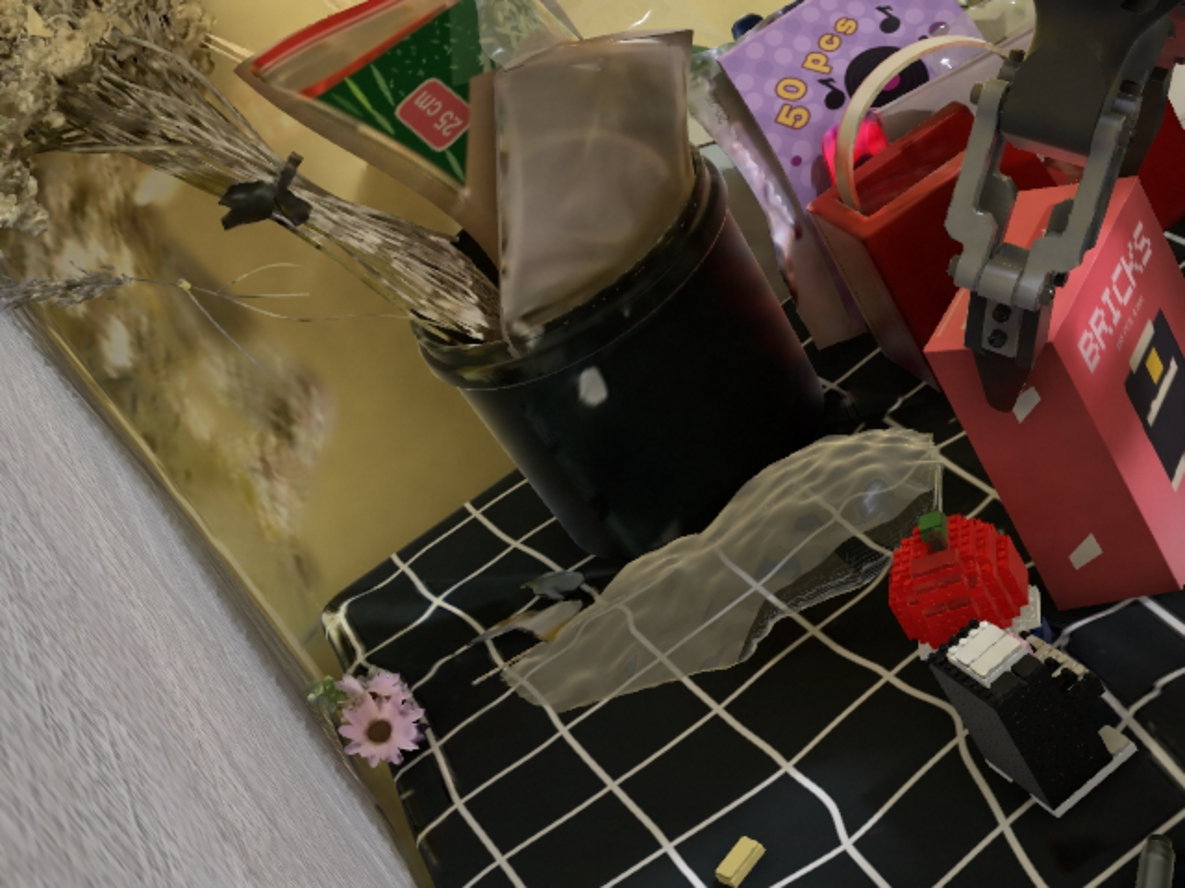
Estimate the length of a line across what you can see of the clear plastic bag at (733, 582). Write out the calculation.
Real span ≈ 16.8 cm
Edge pixels: (552, 709), (932, 444)
Apparent span = √((932 − 552)² + (709 − 444)²) = 463 px
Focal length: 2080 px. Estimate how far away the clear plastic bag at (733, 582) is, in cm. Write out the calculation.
Distance from the camera = focal length × real span ÷ apparent span = 2080 × 16.8 ÷ 463 = 75.5 cm
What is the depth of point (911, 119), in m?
0.806
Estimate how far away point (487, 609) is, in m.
0.840
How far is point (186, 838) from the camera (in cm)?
40.9
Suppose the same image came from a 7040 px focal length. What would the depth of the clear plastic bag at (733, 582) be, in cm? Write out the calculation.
Distance from the camera = focal length × real span ÷ apparent span = 7040 × 16.8 ÷ 463 = 255.4 cm
